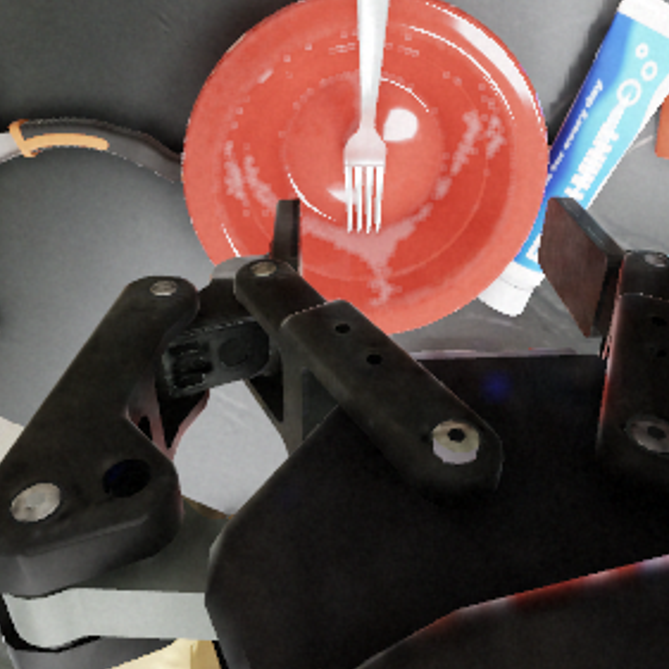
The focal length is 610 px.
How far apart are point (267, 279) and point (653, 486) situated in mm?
71

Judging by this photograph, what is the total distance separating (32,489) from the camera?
0.251ft

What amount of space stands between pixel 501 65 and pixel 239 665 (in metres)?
0.26

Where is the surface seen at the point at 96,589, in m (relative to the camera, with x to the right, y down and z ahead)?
(-0.027, 0.028, 0.076)

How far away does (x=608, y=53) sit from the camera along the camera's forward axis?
0.936 ft

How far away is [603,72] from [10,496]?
31.5 centimetres

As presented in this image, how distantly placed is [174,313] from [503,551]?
6.5cm

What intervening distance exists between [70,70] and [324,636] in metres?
0.32

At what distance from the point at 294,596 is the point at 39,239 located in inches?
13.38

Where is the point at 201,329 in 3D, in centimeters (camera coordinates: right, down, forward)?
(-2.5, -0.2, 11.5)

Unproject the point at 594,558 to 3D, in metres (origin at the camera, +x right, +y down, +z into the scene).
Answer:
(0.029, 0.024, 0.071)

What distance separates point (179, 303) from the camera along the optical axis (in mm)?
110

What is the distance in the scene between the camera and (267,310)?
0.355ft

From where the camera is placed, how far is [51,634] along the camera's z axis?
3.12 inches

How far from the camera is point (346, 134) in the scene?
0.32m

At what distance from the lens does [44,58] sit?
0.967 feet

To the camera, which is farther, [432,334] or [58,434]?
[432,334]

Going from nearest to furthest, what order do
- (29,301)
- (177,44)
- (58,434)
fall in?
(58,434) < (177,44) < (29,301)

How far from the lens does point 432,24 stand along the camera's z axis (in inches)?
9.76

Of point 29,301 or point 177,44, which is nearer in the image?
point 177,44

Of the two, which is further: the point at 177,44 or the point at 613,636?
the point at 177,44

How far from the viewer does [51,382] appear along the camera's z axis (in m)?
0.41

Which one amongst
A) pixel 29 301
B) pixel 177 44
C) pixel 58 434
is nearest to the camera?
pixel 58 434
